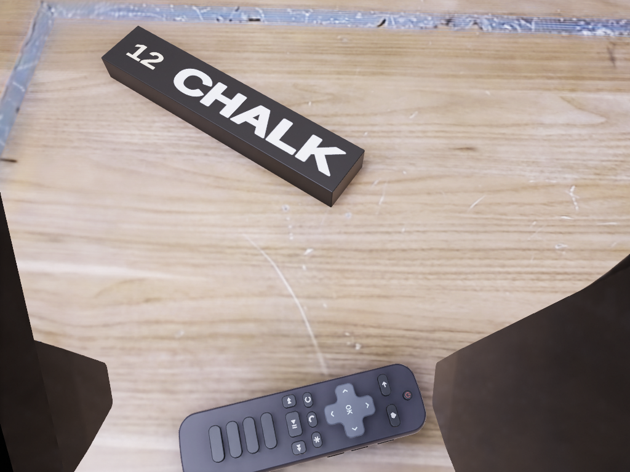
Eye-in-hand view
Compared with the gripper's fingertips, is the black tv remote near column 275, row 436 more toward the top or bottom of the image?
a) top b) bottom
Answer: b
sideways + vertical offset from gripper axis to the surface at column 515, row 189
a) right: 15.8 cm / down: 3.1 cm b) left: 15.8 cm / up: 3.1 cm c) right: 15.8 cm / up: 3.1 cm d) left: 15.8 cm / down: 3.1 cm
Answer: a
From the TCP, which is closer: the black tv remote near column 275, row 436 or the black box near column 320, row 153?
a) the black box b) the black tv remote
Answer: b
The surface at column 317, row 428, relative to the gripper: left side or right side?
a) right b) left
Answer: a
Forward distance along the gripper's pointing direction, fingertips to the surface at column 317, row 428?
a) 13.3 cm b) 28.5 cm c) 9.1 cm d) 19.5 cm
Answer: a
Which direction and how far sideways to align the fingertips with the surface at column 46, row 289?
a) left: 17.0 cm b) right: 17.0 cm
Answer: a
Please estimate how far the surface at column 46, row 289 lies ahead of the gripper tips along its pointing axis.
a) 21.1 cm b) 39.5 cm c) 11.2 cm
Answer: a
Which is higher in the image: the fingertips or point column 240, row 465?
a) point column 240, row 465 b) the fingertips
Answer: b
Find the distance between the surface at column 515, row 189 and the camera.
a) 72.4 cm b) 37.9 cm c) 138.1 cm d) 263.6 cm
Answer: b
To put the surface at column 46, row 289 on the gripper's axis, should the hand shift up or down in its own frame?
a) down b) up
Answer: a
